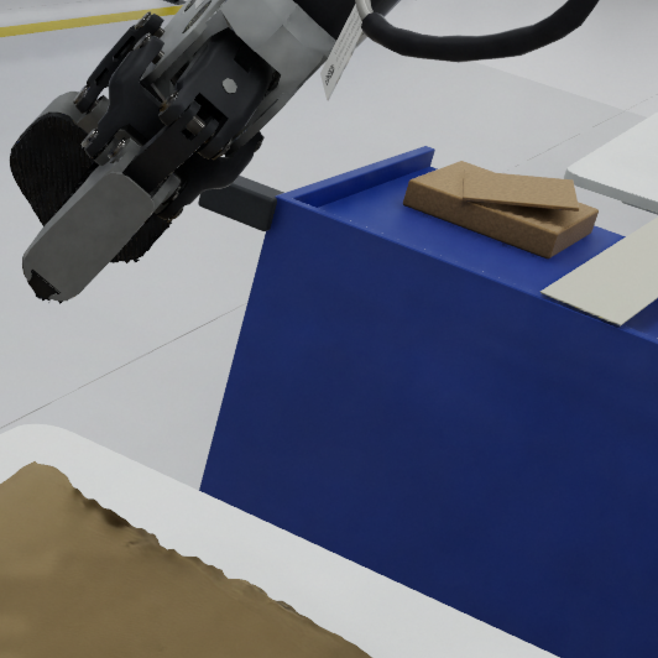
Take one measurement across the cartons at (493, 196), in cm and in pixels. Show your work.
Actual size ≈ 19.5 cm
Edge pixels: (425, 174), (592, 230)
Apparent size = sqrt((592 - 425)^2 + (230 - 174)^2) = 176 px
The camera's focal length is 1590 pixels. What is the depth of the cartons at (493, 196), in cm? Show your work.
Depth = focal length * actual size / apparent size = 1590 * 19.5 / 176 = 176.2 cm
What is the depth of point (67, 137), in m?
0.555
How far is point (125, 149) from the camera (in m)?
0.488
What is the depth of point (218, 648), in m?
0.663
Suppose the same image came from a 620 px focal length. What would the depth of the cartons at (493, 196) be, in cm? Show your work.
Depth = focal length * actual size / apparent size = 620 * 19.5 / 176 = 68.7 cm
